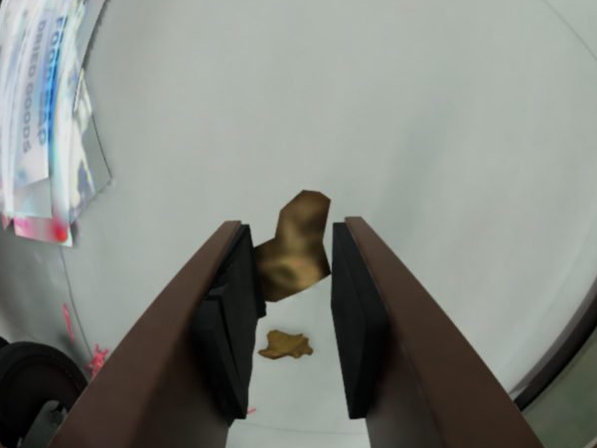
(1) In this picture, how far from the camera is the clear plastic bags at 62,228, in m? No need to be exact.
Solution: 0.18
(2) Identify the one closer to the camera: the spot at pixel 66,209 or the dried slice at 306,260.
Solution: dried slice at 306,260
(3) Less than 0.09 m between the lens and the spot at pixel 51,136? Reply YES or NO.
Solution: NO.
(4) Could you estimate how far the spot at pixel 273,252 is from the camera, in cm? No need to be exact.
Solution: 7
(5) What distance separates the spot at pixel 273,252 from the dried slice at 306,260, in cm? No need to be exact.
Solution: 1
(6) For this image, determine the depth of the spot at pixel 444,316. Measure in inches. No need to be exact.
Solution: 1
